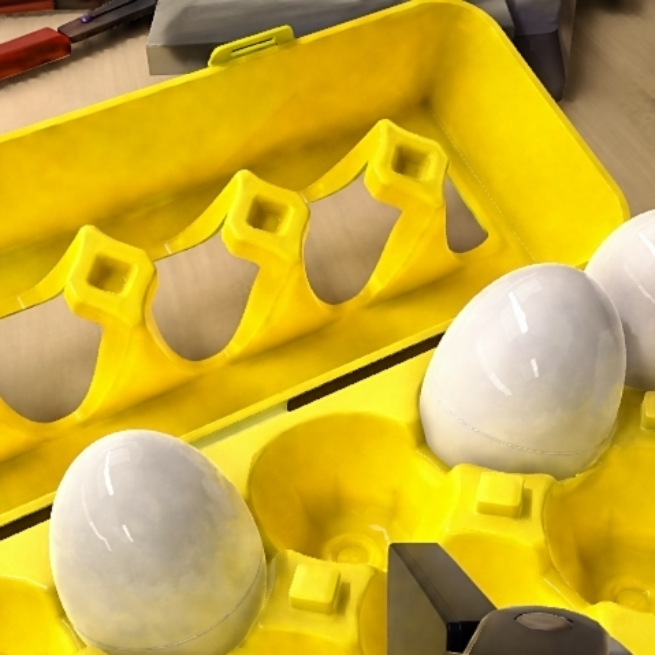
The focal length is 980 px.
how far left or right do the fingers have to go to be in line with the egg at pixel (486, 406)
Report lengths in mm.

65 millimeters right

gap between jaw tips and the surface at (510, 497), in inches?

approximately 4 inches

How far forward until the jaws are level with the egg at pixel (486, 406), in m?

approximately 0.08 meters

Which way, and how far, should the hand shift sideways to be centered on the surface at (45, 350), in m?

0.05 meters left

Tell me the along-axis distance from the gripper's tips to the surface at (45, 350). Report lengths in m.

approximately 0.18 meters

